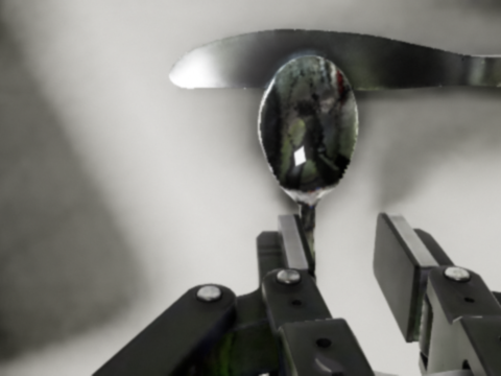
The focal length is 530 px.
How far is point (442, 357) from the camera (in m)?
0.109
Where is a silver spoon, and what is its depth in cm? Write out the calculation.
Position in the image: (306, 104)
Edges: (259, 141), (346, 169)
Size in the image = √((346 - 259)² + (169 - 141)²) = 91 px
Actual size ≈ 2.9 cm
Distance = focal length × actual size / size in the image = 530 × 2.9 / 91 = 16.9 cm
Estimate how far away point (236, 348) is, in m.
0.114
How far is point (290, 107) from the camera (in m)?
0.163
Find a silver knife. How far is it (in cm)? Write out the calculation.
Position in the image: (222, 66)
Edges: (367, 34), (367, 89)
Size in the image = 89 - 34 = 55 px
Actual size ≈ 1.7 cm
Distance = focal length × actual size / size in the image = 530 × 1.7 / 55 = 16.4 cm
